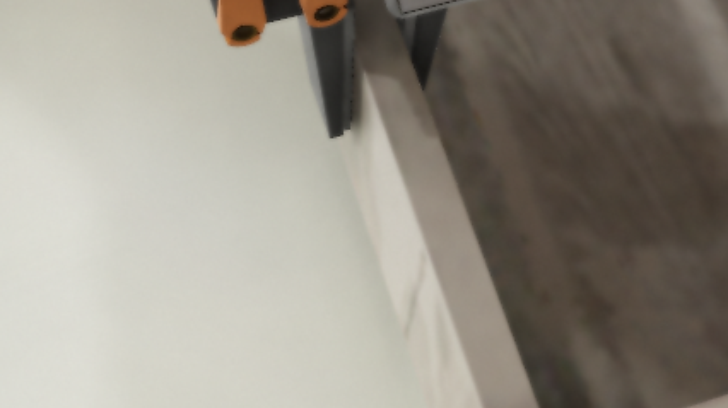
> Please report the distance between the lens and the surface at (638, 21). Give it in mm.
About 332 millimetres
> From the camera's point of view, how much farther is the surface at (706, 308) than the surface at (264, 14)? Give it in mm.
About 84 millimetres
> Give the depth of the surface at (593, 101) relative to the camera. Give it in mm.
About 320 millimetres
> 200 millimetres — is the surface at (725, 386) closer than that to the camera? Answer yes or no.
No
